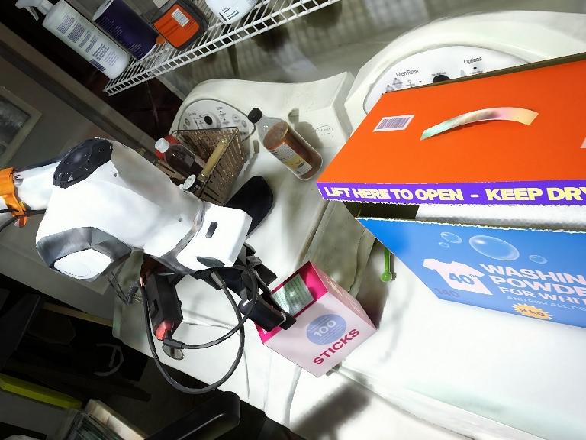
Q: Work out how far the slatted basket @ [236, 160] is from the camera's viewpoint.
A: 1.264 m
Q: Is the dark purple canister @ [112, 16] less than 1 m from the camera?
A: no
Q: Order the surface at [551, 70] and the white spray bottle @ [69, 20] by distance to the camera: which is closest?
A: the surface at [551, 70]
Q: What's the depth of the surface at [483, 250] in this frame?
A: 0.521 m
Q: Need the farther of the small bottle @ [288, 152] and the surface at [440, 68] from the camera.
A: the small bottle @ [288, 152]
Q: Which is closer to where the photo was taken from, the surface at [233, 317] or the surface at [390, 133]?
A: the surface at [390, 133]
